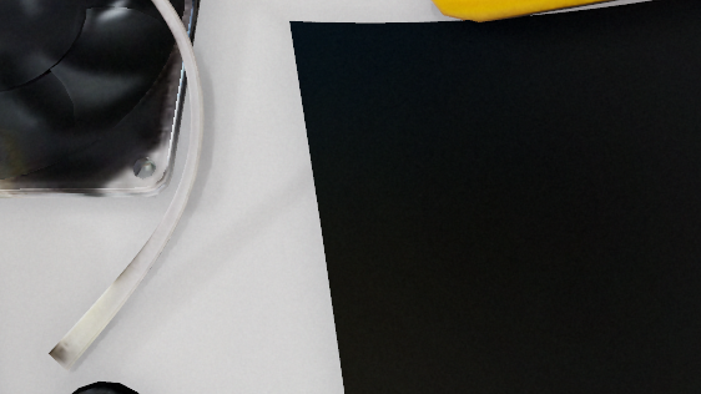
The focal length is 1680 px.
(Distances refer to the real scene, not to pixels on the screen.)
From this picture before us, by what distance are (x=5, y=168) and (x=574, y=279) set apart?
0.12 meters

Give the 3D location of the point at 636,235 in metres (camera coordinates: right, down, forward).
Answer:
(0.057, 0.008, 0.336)

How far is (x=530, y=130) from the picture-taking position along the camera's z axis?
34.0 centimetres

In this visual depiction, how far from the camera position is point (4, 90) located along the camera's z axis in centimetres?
35.1

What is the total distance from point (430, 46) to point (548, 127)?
0.03m

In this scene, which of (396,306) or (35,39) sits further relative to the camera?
(35,39)

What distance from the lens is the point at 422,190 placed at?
1.083 feet

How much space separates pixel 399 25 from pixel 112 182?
6.7cm

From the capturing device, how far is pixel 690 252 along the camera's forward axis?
335 millimetres

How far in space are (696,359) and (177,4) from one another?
130 mm

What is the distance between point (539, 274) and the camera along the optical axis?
13.04 inches

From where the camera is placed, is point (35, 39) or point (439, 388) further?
point (35, 39)

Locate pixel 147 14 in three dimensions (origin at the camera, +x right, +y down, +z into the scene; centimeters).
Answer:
(-4.3, -3.9, 35.4)

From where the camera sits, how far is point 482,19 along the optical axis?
1.124ft

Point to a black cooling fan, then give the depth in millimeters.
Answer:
(5,8), 356 millimeters

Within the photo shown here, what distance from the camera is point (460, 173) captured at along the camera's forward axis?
334 millimetres

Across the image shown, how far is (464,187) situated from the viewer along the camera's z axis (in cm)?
33.3
